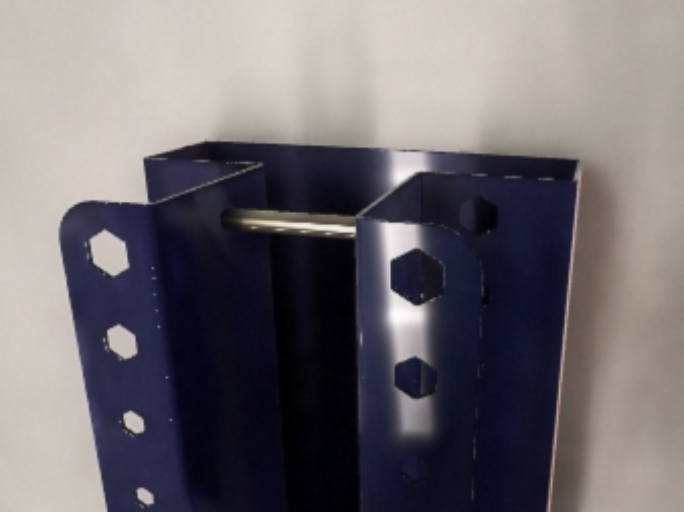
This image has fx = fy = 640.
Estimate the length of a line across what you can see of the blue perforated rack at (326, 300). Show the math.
True size ≈ 11.9 cm
Opposite edges: (89, 403), (560, 403)
Size in the image = 560 - 89 = 471 px
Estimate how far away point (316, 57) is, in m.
0.195
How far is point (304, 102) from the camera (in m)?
0.201
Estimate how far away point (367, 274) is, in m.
0.123
